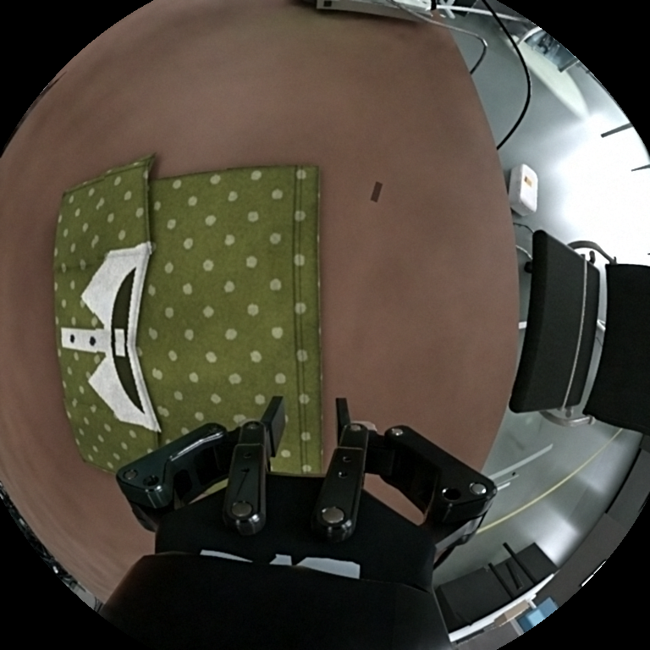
Operator: How far from the camera would you say the white box at [525, 197] is, in m? Leave out the unit.
Robot: 0.843
Operator: Of point [455, 237] and point [564, 348], which lies nearer to the camera?
Robot: point [455, 237]
Operator: How big is the depth gap between the chair at [564, 283] and point [251, 436], in m? Leave out the unit.
Robot: 0.386
Operator: Please report the distance between the lens and point [66, 248]. I need it in m. Leave out the unit.
Robot: 0.149
Operator: Which is nearer in depth, point [110, 311] or point [568, 306]?
Robot: point [110, 311]
Operator: Point [285, 250] is how far from the camera, in m? Leave out the unit.
Robot: 0.182
